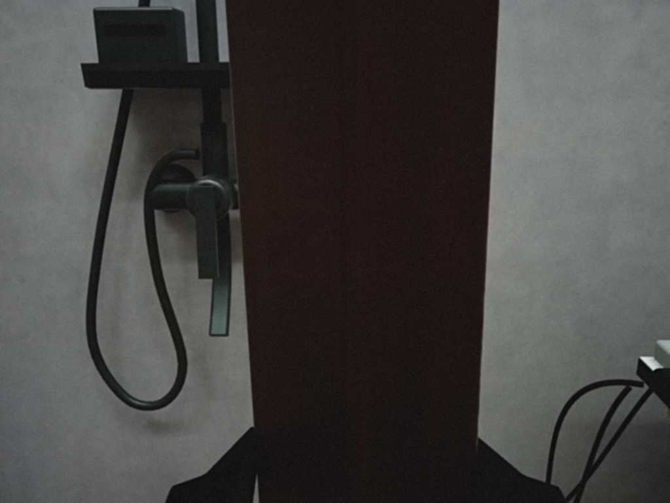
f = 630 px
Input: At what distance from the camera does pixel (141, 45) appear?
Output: It's roughly 74.6 centimeters from the lens.
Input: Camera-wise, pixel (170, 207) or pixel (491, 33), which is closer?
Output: Pixel (491, 33), by the look of it.
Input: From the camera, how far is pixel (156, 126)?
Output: Roughly 88.4 centimeters from the viewpoint.
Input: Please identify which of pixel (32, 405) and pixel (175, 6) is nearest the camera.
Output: Closer: pixel (175, 6)
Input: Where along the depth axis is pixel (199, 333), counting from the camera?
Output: Around 97.2 centimeters.
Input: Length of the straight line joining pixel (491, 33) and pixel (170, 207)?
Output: I get 77.3 centimeters.
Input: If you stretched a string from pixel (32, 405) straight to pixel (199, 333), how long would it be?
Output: Just about 30.6 centimeters.
